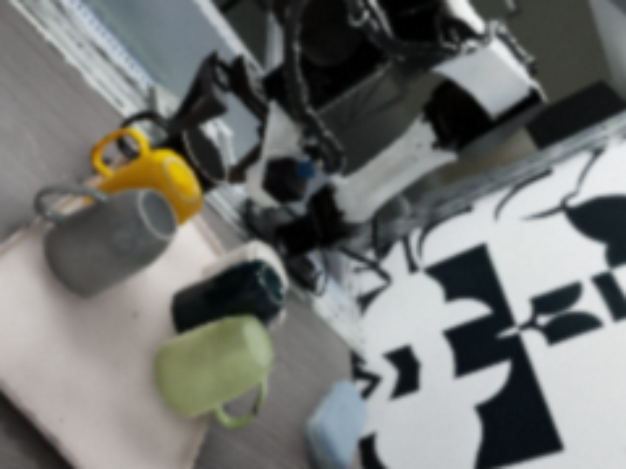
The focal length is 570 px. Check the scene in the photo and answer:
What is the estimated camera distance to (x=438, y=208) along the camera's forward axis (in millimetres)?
1227

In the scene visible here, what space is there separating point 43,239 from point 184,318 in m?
0.175

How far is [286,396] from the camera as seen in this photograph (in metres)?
0.787

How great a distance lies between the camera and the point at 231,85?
0.517 metres

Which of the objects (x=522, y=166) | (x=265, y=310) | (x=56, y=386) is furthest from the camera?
(x=522, y=166)

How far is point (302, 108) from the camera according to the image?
0.407 m

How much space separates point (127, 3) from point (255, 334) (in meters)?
0.592

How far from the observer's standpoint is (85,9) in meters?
0.750

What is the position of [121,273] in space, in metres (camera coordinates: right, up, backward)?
(-0.173, -0.036, -0.500)

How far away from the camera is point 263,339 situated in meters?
0.574

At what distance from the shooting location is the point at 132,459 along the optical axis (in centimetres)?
49.2

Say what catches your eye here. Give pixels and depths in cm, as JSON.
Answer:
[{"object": "grey mug", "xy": [98, 260], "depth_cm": 48.6}, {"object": "tray", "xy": [1, 300], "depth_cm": 44.2}, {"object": "light blue pencil case", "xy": [344, 407], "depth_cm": 83.8}]

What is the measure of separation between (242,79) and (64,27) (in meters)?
0.327

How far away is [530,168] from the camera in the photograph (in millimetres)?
1166

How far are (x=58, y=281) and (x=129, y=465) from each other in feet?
0.567

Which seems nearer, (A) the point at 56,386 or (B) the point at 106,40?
(A) the point at 56,386

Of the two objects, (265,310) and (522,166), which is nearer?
(265,310)

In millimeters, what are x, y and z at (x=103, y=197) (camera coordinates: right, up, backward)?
(-186, 32, -488)
